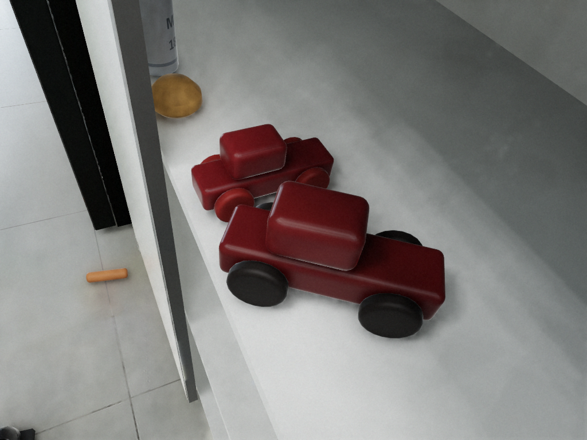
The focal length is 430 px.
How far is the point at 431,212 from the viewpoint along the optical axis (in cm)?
42.1

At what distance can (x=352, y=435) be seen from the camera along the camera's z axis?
28.0cm

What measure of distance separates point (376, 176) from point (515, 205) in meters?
0.144

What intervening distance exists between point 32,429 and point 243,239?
0.872 m

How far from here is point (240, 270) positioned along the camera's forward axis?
303 millimetres

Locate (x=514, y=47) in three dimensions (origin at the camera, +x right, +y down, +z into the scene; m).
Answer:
(0.338, -0.263, 0.662)

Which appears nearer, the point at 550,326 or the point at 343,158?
the point at 550,326

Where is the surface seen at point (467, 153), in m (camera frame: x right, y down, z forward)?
(0.197, -0.076, 0.490)

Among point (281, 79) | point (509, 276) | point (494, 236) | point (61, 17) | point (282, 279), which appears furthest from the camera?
point (61, 17)

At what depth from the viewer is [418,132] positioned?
0.506 m

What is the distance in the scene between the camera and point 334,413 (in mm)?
288

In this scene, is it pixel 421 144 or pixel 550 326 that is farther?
pixel 421 144

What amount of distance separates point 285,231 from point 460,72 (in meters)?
0.463

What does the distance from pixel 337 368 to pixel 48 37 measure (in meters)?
0.830

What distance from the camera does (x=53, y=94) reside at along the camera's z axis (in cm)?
88.9

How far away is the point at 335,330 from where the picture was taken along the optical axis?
0.327 metres

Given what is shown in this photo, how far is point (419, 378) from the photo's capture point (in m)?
0.310
